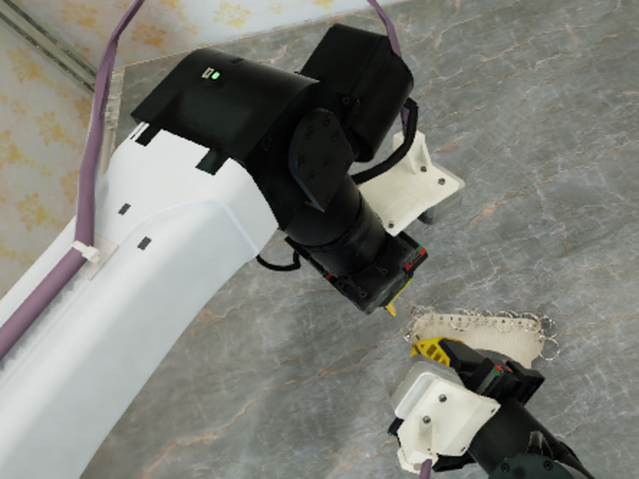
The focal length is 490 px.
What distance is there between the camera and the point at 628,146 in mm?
533

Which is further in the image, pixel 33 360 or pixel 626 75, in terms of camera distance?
pixel 626 75

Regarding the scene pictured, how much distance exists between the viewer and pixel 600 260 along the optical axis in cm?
50.4

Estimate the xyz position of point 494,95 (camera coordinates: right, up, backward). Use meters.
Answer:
(0.223, 0.183, -0.609)

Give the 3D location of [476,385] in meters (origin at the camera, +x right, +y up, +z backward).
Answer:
(0.120, -0.111, -0.363)

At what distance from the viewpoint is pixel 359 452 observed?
1.718ft

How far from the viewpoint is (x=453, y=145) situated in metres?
0.605

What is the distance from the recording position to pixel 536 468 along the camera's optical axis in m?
0.262

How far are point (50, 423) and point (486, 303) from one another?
1.469 ft

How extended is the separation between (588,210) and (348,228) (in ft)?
1.145

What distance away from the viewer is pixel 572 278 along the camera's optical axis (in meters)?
0.508

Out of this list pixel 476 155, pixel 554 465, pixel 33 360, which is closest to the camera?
pixel 33 360

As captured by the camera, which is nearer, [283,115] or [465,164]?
[283,115]

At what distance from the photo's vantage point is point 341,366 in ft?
1.842

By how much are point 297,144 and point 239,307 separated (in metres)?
0.443

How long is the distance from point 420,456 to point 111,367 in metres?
0.211

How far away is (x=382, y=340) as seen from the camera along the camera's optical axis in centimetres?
55.5
